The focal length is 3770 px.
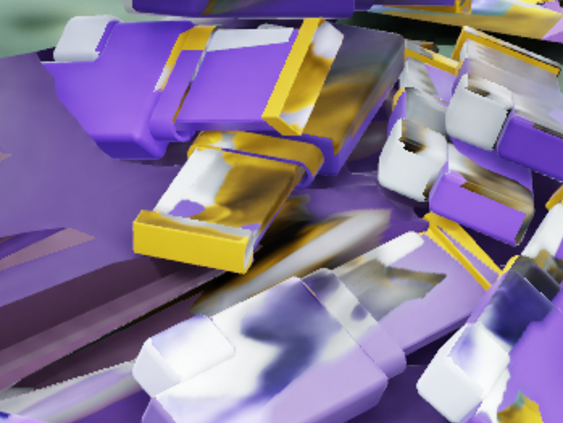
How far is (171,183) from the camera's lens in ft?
3.746

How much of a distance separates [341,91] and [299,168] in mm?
39

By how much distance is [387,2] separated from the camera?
1218 millimetres

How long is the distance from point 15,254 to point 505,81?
6.67 inches

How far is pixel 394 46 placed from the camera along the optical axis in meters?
1.187

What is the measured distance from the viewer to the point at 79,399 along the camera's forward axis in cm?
109.2

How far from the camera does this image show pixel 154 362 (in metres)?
1.060

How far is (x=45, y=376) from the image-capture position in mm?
1111

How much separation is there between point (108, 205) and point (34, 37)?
0.552 feet

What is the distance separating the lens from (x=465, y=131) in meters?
1.142

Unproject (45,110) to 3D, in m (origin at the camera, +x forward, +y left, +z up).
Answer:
(1.176, 0.073, 0.031)

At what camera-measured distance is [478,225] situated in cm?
112.1

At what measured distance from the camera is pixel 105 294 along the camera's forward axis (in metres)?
1.115

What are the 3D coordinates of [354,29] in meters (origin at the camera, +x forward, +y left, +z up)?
(1.195, -0.023, 0.058)

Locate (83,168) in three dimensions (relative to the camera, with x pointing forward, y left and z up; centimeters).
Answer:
(114.8, 6.0, 1.3)

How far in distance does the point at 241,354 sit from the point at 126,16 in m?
0.256
